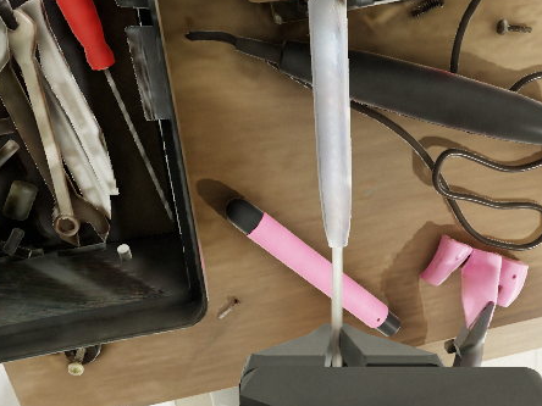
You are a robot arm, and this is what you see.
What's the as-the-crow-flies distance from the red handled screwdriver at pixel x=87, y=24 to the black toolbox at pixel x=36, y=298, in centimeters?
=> 14.3 cm.
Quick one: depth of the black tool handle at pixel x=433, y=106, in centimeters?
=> 32.2 cm.
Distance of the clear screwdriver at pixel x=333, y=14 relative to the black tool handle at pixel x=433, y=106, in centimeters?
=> 16.2 cm.
